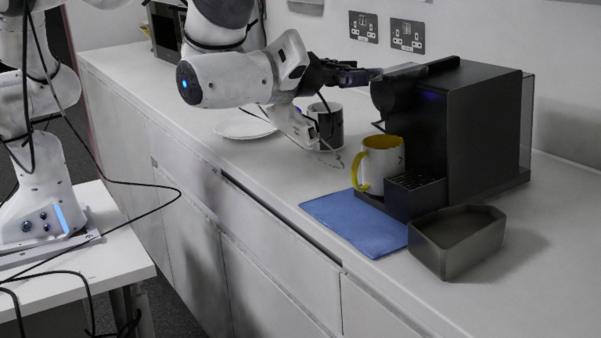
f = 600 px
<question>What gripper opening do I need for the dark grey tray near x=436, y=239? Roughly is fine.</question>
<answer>approximately 4 in</answer>
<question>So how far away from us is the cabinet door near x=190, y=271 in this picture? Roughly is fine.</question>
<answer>approximately 80 in</answer>
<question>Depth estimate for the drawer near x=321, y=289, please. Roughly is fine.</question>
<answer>approximately 46 in</answer>
